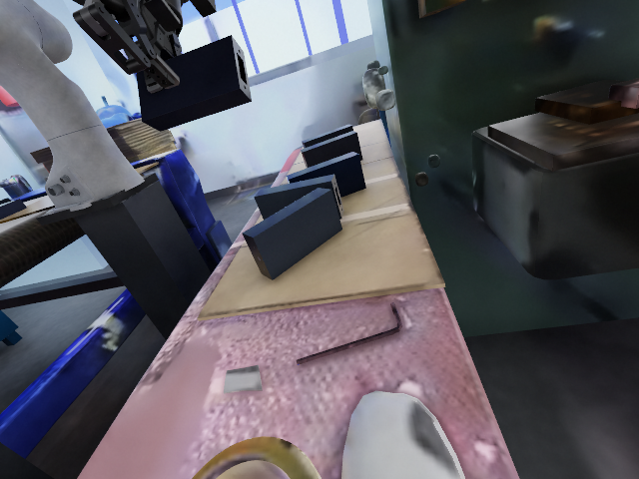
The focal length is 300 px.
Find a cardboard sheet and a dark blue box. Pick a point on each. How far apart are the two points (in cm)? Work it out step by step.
Cardboard sheet: at (354, 260), depth ≈ 42.7 cm
Dark blue box: at (221, 79), depth ≈ 39.1 cm
Gap in the image plane ≈ 30.2 cm
Depth gap = 42.7 − 39.1 = 3.6 cm
Straight-line distance = √(gap in the image plane² + depth gap²) = √(30.2² + 3.6²) = 30.4 cm
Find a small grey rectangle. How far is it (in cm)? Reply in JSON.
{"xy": [234, 383], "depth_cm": 30.7}
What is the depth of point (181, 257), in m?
0.784
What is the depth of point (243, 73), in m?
0.420
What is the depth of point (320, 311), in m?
0.365
